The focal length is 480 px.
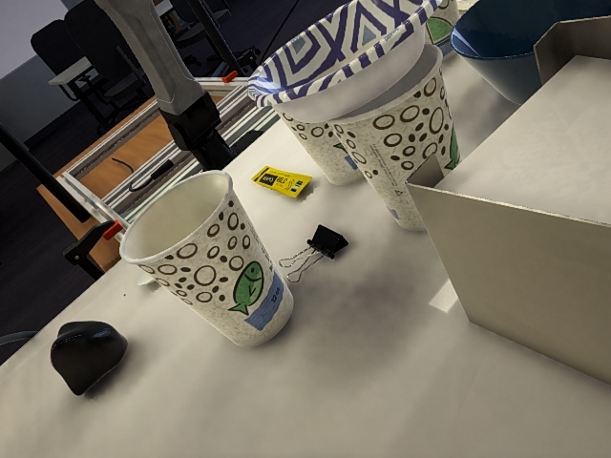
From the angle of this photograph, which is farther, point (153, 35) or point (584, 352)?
point (153, 35)

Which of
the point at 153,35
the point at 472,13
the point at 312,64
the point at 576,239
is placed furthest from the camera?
the point at 153,35

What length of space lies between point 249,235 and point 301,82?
0.13 meters

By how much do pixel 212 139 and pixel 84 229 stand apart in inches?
18.37

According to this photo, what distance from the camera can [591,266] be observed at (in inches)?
7.00

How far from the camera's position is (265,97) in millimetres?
294

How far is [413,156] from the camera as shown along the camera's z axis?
0.32 m

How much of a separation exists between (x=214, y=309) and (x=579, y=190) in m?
0.23

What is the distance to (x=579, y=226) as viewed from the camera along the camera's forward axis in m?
0.17

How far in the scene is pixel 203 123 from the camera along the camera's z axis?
0.80 metres

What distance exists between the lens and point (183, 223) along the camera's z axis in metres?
0.37

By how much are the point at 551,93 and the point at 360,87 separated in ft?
0.34

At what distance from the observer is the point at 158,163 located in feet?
3.52

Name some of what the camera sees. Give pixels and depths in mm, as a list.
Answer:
- cup (216, 261): 306 mm
- napkin holder (557, 276): 197 mm
- patterned paper bowl (331, 49): 382 mm
- binder clip (335, 240): 392 mm
- yellow packet (271, 176): 542 mm

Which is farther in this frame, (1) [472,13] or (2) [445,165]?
(1) [472,13]

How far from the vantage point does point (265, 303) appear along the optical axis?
1.127 ft

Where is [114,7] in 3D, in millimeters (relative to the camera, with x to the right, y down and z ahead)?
(-254, -295, 637)

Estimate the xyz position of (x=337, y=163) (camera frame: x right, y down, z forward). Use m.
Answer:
(0.029, -0.060, 0.445)
